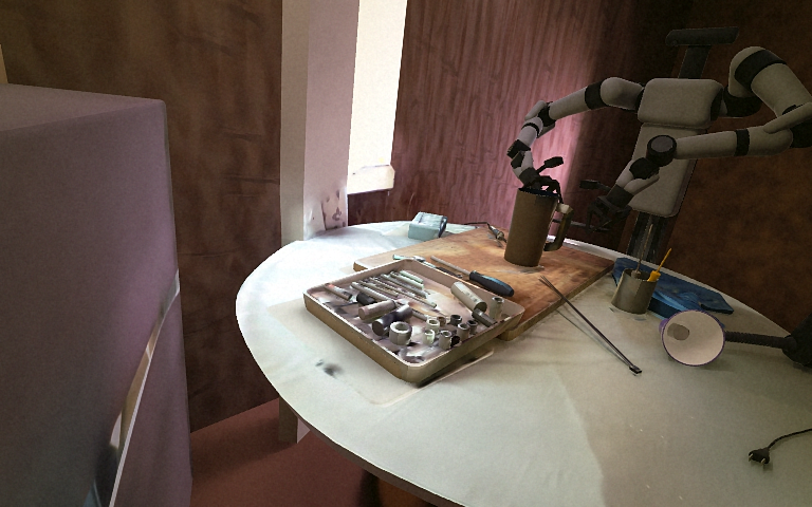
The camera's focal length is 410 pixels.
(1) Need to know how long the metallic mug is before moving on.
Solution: 217 millimetres.
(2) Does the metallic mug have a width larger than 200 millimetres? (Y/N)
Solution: N.
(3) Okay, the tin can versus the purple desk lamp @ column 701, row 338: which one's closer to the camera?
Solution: The purple desk lamp.
